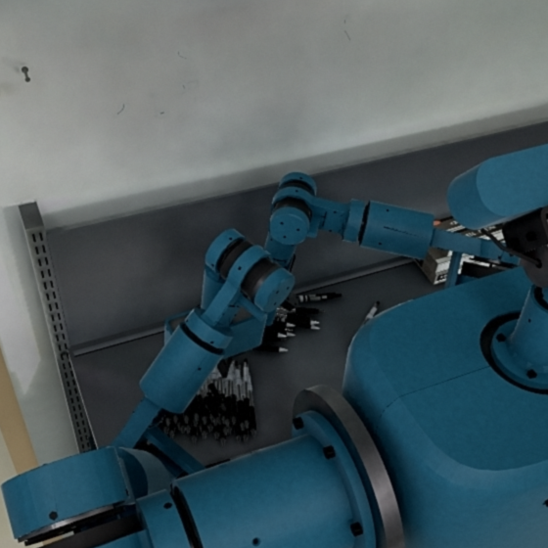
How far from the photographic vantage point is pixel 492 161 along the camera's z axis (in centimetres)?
54.1

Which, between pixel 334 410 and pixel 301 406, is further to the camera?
pixel 301 406

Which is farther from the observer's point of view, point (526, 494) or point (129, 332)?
point (129, 332)

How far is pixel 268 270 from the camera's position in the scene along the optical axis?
91.8 cm

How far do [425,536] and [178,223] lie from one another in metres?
0.758

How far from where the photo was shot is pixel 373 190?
4.587 feet

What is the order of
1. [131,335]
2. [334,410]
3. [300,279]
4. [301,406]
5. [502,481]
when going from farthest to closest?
[300,279] > [131,335] > [301,406] > [334,410] > [502,481]

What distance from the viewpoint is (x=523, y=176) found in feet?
1.792

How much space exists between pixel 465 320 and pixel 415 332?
0.156 feet

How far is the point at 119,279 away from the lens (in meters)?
1.296

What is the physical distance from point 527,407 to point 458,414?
0.056 m

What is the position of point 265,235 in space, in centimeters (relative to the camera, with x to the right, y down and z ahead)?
(-1.5, -6.8, 136.5)

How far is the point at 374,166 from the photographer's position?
53.53 inches

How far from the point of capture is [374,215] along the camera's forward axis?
42.89 inches

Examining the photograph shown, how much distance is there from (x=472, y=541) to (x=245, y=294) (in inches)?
17.12

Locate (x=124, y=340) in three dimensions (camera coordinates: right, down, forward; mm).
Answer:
(-264, 117, 1367)

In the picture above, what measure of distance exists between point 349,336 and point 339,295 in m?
0.096

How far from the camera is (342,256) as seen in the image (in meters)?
1.487

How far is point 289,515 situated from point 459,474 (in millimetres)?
134

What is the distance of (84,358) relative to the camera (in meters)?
1.335

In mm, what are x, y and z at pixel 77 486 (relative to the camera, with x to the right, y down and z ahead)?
(-147, 160, 579)

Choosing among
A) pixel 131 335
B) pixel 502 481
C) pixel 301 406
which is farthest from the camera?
pixel 131 335

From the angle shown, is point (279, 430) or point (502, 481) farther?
point (279, 430)
